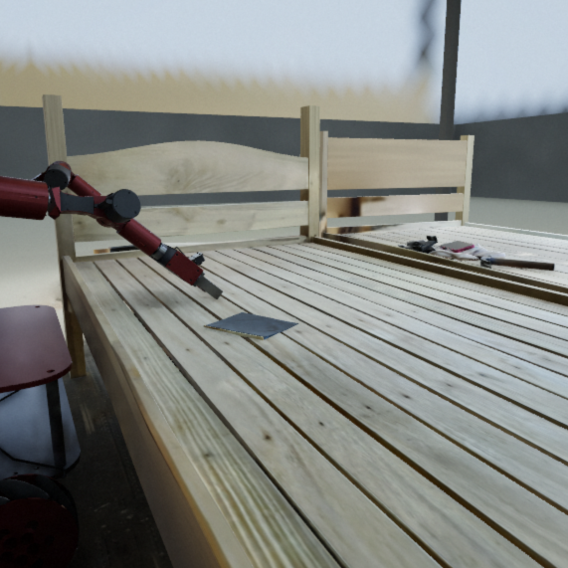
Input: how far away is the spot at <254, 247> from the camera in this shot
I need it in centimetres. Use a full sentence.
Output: The distance between the lens and the spot at <254, 247> is 192.0 cm.
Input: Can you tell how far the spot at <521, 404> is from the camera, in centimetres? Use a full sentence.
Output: The camera sees the spot at <521, 404> at a depth of 64.6 cm.
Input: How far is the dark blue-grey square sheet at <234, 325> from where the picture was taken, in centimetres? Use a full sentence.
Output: Seen from the camera, the dark blue-grey square sheet at <234, 325> lies at a depth of 95.9 cm.
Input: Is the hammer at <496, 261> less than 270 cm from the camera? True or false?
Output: True.
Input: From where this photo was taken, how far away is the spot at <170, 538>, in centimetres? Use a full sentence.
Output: Relative to the camera, the spot at <170, 538> sits at a depth of 50.5 cm.
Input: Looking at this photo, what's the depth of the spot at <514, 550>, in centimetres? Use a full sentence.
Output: In this image, the depth of the spot at <514, 550> is roughly 40.4 cm.
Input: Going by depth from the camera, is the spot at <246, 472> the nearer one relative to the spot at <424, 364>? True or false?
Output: True.
